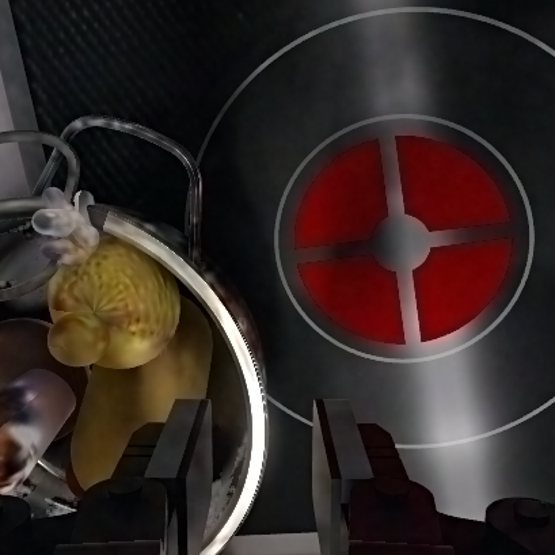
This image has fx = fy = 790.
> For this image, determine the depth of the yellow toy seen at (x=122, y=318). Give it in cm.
~16.3 cm
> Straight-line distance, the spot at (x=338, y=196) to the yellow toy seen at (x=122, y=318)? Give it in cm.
~6.0 cm
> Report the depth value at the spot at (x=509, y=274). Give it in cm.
~18.5 cm
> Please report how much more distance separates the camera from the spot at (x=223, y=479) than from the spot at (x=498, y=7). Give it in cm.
~3.3 cm
